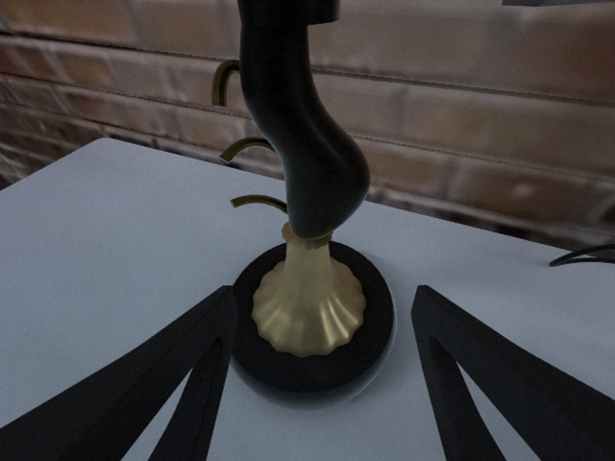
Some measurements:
What distance is the table lamp seen at (312, 287) from the camera at? Give it in cm. 16.4 cm.
Can you tell how far the surface at (517, 75) is from the camera? Give it in cm. 19.3 cm.
The surface at (131, 4) — depth? Give it in cm. 28.4 cm.
Estimate, in the real 3D scene, the distance from the table lamp seen at (312, 287) to the surface at (517, 75). Give it in cm. 22.6 cm.
Which of the surface at (317, 186) and the surface at (21, 146) is at the front, depth-wise? The surface at (317, 186).
Between the surface at (285, 75) and the surface at (559, 65), which is further from where the shot was taken? The surface at (559, 65).
Distance of the surface at (315, 283) from camera < 10 cm? No.
